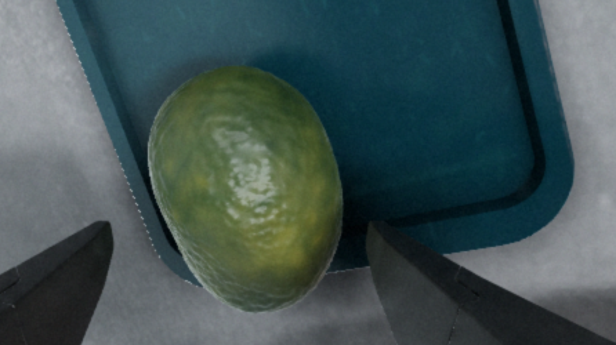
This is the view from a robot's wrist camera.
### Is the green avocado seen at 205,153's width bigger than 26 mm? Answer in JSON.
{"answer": true}

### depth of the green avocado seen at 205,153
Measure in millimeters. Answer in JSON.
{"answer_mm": 140}

